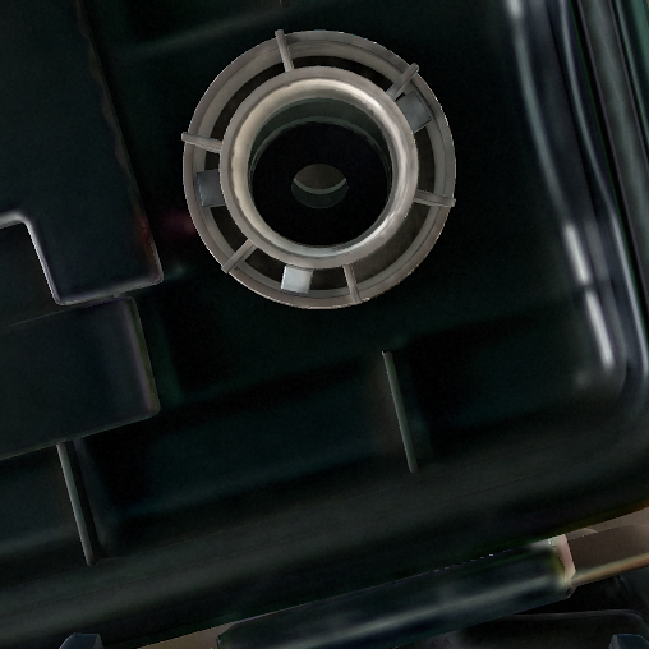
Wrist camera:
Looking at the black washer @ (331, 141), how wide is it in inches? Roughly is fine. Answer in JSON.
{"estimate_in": 1}
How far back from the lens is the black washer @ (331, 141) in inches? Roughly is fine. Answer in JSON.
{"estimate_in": 7}
